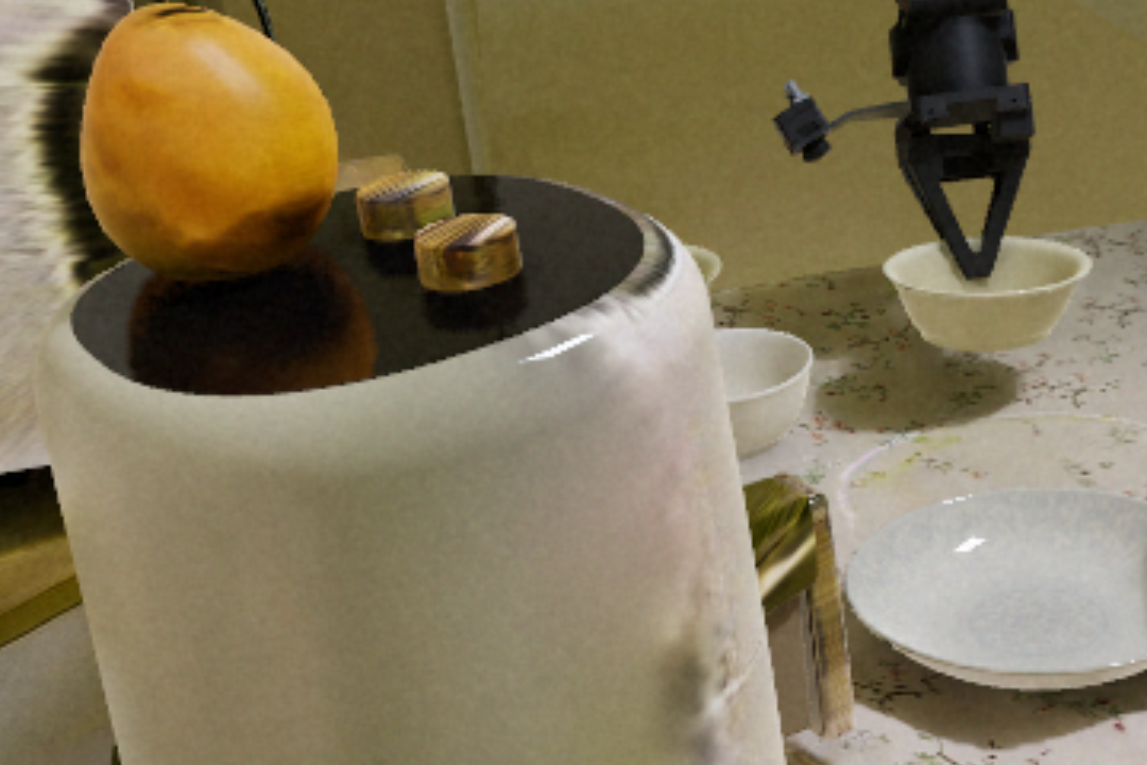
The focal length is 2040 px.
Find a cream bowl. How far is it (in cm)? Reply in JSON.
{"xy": [935, 298], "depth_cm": 110.8}
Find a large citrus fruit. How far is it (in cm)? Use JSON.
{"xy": [230, 173], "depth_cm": 67.6}
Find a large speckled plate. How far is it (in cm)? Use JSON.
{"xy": [1062, 591], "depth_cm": 94.9}
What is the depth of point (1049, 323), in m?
1.12
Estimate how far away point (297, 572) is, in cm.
61.3
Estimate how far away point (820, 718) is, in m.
0.84
